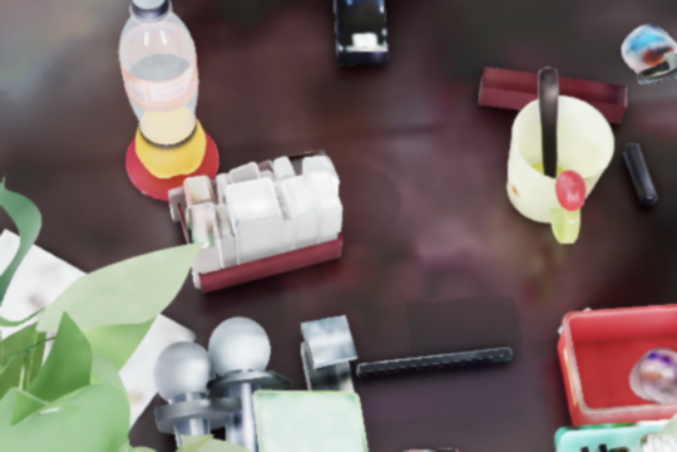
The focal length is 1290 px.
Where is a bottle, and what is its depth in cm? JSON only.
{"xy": [169, 117], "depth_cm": 114.2}
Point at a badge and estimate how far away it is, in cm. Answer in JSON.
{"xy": [671, 371], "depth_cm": 117.5}
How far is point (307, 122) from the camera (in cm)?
128.7
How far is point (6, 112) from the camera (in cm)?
126.6
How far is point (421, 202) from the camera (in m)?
1.252
